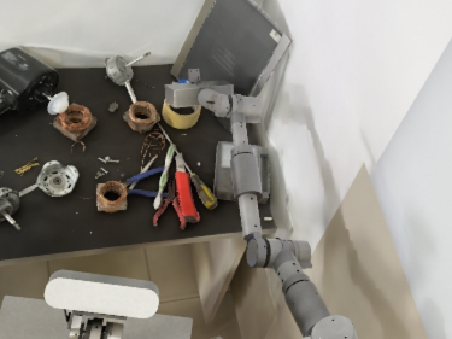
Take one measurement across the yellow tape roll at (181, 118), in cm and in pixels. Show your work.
True size ~ 9.6 cm
Edge pixels: (161, 113), (198, 118)
Apparent size = sqrt((198 - 161)**2 + (118 - 113)**2) = 37 px
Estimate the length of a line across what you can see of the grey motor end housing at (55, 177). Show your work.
True size ~ 8.6 cm
Edge pixels: (41, 170), (73, 186)
Apparent size = sqrt((73 - 41)**2 + (186 - 170)**2) = 36 px
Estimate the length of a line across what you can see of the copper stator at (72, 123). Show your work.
True size ~ 8.4 cm
Edge pixels: (63, 133), (87, 109)
Apparent size = sqrt((87 - 63)**2 + (133 - 109)**2) = 34 px
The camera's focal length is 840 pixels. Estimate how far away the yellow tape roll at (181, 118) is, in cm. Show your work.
Distance from the camera = focal length * true size / apparent size = 840 * 9.6 / 37 = 217.9 cm
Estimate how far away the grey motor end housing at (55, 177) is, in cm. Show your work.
Distance from the camera = focal length * true size / apparent size = 840 * 8.6 / 36 = 200.7 cm
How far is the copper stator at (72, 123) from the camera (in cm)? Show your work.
Distance from the camera = focal length * true size / apparent size = 840 * 8.4 / 34 = 207.5 cm
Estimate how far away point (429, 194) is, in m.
1.50
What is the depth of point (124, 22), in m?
2.19
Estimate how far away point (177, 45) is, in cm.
232.6
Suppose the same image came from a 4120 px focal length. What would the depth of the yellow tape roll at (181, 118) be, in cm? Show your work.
Distance from the camera = focal length * true size / apparent size = 4120 * 9.6 / 37 = 1069.0 cm
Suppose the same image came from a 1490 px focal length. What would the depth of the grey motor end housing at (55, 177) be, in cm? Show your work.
Distance from the camera = focal length * true size / apparent size = 1490 * 8.6 / 36 = 355.9 cm
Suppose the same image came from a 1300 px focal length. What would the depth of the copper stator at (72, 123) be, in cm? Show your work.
Distance from the camera = focal length * true size / apparent size = 1300 * 8.4 / 34 = 321.2 cm
